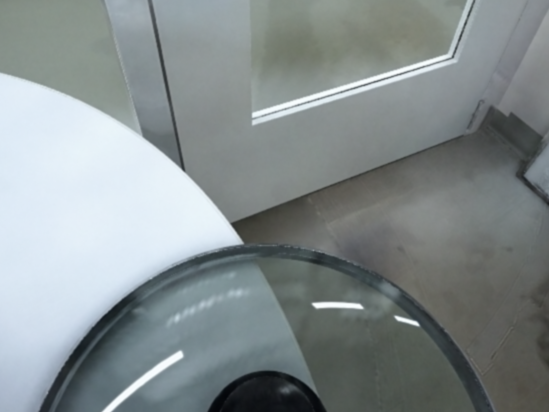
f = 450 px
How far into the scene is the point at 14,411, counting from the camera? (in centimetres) Around 24.8 centimetres.
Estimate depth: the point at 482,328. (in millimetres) Around 1052 millimetres.
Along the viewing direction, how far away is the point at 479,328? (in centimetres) Around 105.1 centimetres.
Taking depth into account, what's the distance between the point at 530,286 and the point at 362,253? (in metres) Around 0.418 metres.
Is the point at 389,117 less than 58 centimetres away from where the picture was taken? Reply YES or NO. NO.
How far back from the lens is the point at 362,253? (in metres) Around 1.173 metres.
